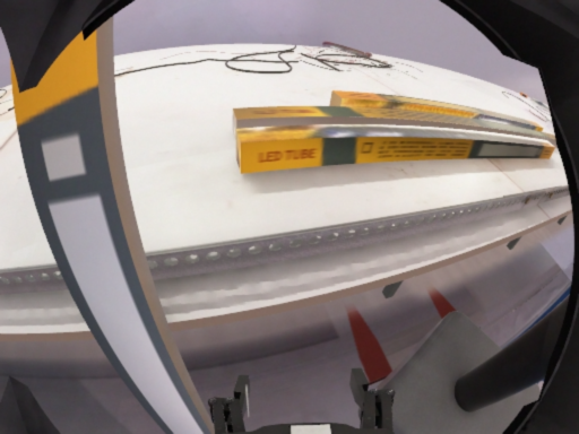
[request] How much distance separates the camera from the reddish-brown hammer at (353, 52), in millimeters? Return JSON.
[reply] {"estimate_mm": 1266}
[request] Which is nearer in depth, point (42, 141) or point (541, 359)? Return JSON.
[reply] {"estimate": "point (42, 141)"}
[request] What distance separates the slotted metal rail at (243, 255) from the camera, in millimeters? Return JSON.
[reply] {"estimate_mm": 258}
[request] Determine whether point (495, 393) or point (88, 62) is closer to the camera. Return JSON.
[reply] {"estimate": "point (88, 62)"}
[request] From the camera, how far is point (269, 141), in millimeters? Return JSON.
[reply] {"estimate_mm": 363}
